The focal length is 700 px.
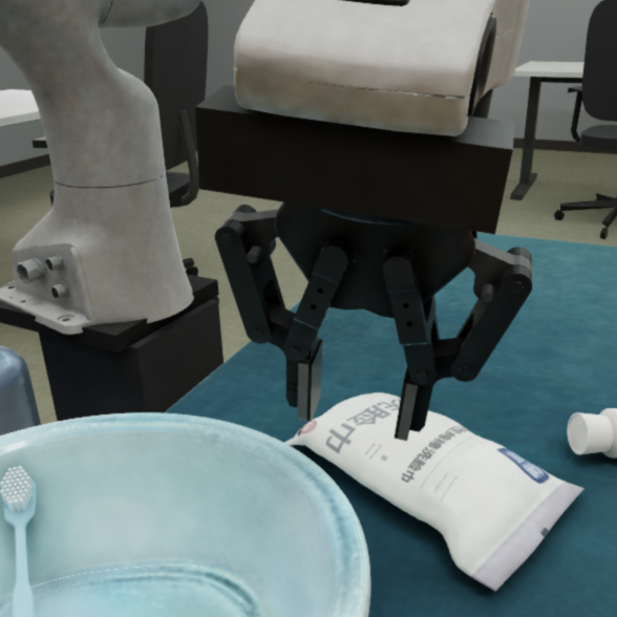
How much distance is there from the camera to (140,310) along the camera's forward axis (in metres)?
0.73

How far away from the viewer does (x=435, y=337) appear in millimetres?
324

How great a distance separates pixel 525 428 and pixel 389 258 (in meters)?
0.33

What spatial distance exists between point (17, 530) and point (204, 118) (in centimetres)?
27.3

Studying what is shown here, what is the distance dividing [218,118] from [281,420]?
1.299 feet

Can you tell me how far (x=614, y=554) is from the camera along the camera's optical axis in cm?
41.8

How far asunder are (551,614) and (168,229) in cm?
52.6

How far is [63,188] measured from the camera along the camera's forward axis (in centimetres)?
69.8

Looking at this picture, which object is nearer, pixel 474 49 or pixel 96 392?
pixel 474 49

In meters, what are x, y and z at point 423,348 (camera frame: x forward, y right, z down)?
(0.306, 0.051, 0.018)

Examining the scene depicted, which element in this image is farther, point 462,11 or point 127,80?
point 127,80

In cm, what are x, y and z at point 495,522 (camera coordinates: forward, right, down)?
(41.7, 11.4, 13.0)

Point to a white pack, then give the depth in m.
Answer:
(490, 540), 0.408 m

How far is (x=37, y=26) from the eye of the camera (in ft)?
1.99

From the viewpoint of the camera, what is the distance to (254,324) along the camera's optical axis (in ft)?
1.06

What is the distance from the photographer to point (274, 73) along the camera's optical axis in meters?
0.18

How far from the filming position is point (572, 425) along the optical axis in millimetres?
510

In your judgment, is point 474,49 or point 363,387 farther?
point 363,387
